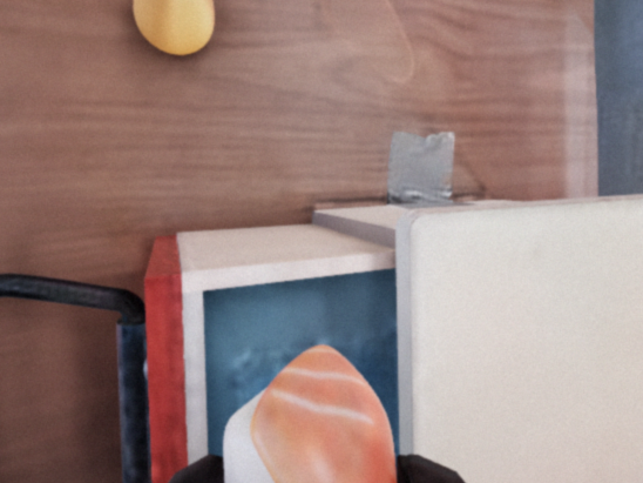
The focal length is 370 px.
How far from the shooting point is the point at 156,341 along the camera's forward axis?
98mm

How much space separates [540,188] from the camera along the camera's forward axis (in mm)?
263

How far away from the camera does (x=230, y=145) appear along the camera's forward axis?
17.7 cm

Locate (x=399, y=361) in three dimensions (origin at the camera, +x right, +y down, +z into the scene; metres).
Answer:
(0.024, 0.035, 0.121)

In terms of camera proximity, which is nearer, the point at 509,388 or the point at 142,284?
the point at 509,388

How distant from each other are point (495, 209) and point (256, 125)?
0.119m

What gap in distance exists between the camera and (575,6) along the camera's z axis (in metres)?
0.252

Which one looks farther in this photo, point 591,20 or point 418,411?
point 591,20

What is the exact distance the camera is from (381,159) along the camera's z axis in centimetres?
21.1

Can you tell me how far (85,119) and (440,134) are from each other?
0.191 meters

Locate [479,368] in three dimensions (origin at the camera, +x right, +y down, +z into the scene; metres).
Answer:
(0.051, 0.038, 0.125)

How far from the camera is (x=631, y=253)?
0.147 m

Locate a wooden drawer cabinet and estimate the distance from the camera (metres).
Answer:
[600,335], 0.146 metres

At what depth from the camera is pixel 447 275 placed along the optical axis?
0.115m

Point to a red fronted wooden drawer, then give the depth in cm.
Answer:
[154,340], 9.8 cm

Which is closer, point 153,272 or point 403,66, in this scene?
point 153,272

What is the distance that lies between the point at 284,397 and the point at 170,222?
0.128 meters

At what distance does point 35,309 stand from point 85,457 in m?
0.072

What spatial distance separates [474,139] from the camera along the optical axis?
9.22 inches
